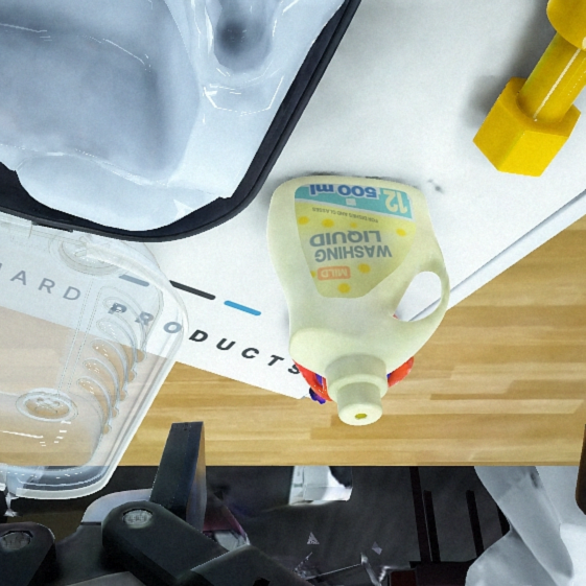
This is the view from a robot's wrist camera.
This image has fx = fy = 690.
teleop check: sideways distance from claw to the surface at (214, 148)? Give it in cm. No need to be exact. 4 centimeters to the left
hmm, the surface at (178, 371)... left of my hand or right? left
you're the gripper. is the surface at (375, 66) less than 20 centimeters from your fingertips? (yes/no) yes
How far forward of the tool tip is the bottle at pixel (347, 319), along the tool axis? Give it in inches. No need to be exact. 2 inches
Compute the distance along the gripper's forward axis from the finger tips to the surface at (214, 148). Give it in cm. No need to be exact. 3 centimeters
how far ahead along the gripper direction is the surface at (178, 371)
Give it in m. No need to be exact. 0.40 meters
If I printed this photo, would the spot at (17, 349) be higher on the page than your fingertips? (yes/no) yes
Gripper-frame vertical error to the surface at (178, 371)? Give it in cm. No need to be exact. 13 centimeters down
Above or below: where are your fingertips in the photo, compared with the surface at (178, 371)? below
